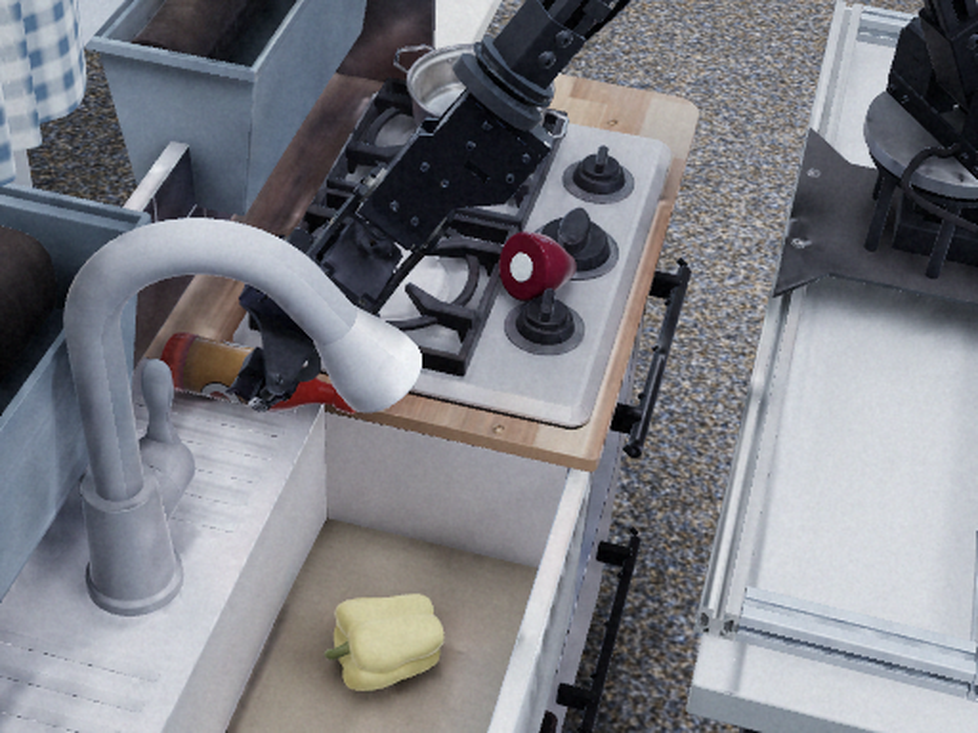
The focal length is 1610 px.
Confirm or deny: the stove knob near (537, 327) is wider than 55mm.
no

Based on this photo, what's the distance between the yellow fruit near (382, 630) and the faucet near (365, 380)? Report lengths in millimeters. Digits only.
214

To grasp the yellow fruit near (382, 630), what opening width is needed? Report lengths in millimeters. Digits only.
61

What's the spatial distance between the tap lever near (170, 457) and the stove knob near (537, 327)? Report lengths in millimeters. Digits only.
247

